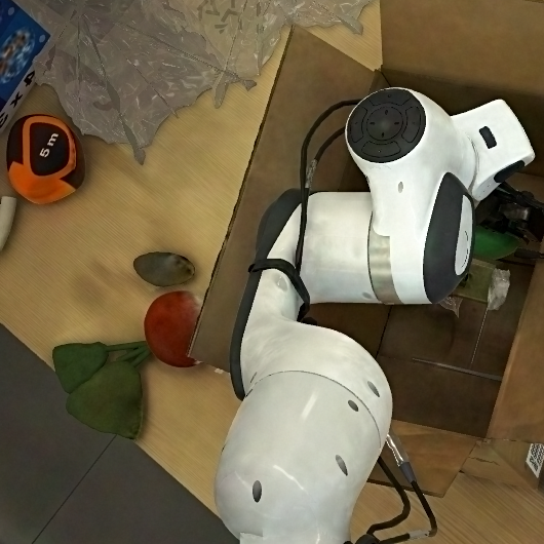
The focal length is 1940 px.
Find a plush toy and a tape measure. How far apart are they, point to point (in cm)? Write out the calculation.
Plush toy: at (116, 385), depth: about 210.5 cm
Tape measure: at (54, 146), depth: about 217.4 cm
Difference across the image: about 27.5 cm
Depth difference = 217.4 - 210.5 = 6.9 cm
Total distance = sqrt(difference across the image^2 + depth difference^2) = sqrt(27.5^2 + 6.9^2) = 28.4 cm
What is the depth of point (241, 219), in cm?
176.3
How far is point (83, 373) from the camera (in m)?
2.122
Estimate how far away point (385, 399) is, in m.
1.453
